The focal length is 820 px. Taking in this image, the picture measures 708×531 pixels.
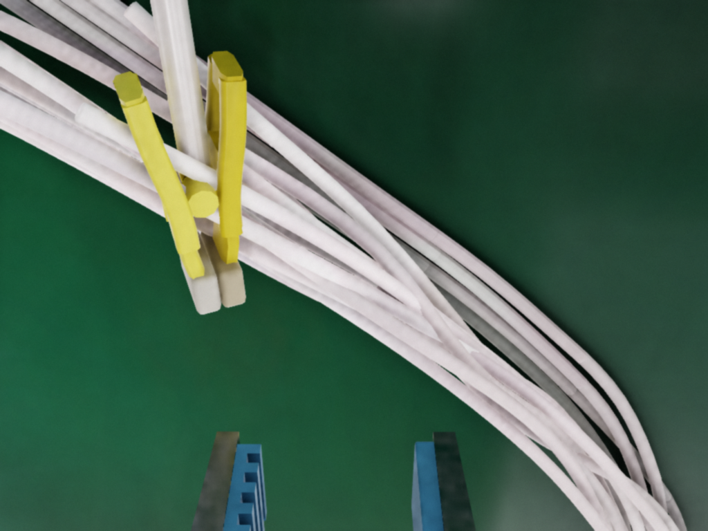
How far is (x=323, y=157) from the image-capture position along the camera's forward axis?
19.4 cm

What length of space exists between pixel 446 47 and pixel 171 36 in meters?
0.06

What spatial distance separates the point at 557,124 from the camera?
7.42 inches

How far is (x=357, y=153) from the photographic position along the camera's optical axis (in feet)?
0.65

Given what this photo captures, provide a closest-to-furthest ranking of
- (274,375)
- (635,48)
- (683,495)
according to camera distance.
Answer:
(635,48), (274,375), (683,495)

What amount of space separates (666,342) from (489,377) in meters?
0.06

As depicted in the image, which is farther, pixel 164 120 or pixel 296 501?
pixel 296 501

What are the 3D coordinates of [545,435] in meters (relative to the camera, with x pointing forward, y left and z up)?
(0.220, -0.052, -0.046)

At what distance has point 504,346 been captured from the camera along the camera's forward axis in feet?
0.75

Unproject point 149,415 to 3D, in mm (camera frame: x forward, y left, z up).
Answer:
(269, 67, -50)

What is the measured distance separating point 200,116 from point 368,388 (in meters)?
0.12

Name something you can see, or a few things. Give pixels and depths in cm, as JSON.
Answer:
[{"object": "pinkish-white wire", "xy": [566, 367], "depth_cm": 23.1}]

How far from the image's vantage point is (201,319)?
9.40 inches

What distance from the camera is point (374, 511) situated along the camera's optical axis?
0.29m

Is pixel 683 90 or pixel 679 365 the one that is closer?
pixel 683 90

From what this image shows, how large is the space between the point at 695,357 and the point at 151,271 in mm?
156

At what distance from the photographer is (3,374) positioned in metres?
0.26

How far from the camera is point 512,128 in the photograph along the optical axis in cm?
19.0
